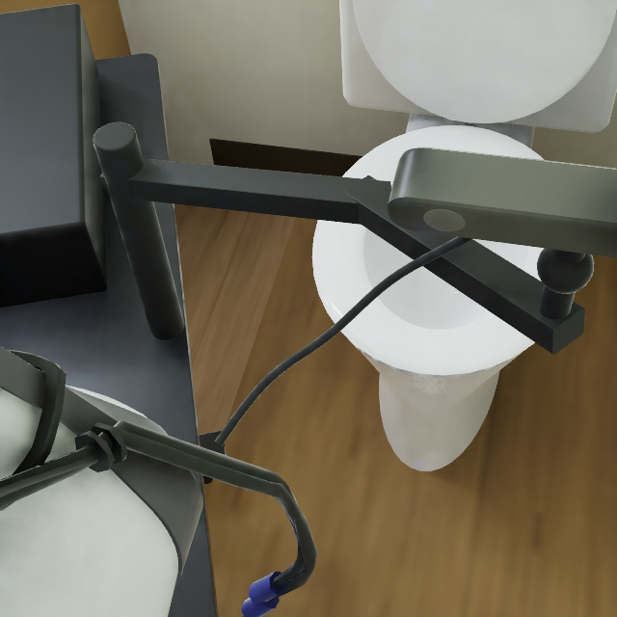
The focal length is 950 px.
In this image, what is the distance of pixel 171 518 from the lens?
1.017 feet

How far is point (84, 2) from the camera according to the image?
1.61 meters

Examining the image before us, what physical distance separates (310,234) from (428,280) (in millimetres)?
414

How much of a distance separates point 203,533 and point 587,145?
1.28m

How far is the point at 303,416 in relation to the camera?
1.64 m

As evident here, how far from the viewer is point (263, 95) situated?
1831 mm

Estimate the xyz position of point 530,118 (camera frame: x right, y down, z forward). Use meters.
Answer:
(0.343, -0.294, 1.468)

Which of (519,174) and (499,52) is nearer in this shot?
(519,174)

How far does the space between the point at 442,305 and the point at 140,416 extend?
1.23 metres

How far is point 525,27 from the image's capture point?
1.31m

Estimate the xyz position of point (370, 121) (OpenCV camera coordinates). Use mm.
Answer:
(119, -357, 1819)

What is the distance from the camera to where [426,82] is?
1423 mm

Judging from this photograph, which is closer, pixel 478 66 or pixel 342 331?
pixel 342 331

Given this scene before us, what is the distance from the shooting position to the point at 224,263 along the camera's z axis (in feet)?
6.13

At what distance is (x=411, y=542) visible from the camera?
4.864 feet

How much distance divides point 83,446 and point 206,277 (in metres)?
1.58

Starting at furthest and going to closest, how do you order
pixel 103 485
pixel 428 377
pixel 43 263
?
1. pixel 428 377
2. pixel 43 263
3. pixel 103 485

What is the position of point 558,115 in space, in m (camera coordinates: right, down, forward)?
(0.382, -0.295, 1.451)

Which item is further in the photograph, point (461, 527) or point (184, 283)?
point (184, 283)

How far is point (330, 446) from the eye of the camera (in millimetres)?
1597

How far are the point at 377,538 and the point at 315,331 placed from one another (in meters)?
0.42

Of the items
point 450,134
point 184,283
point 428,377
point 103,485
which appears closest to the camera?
point 103,485

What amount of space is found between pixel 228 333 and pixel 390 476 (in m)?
0.42
